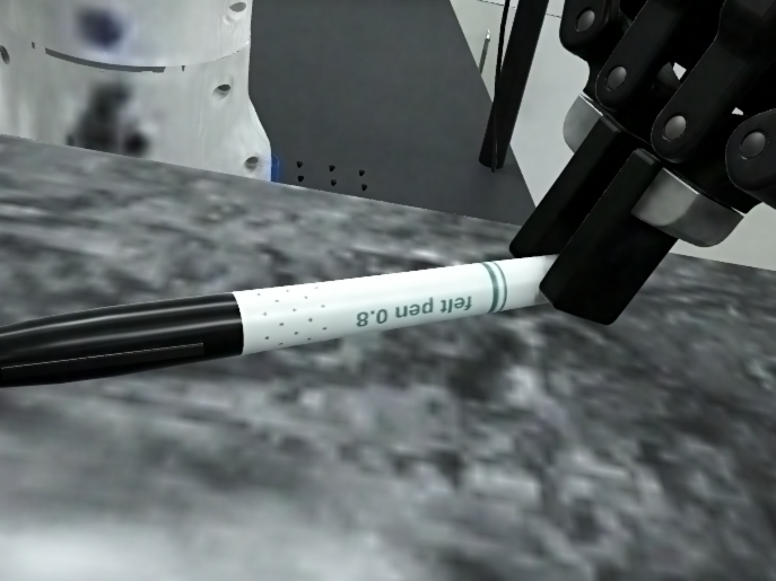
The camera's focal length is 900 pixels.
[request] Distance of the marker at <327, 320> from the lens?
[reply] ~0.174 m
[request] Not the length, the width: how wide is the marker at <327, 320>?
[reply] ~0.011 m
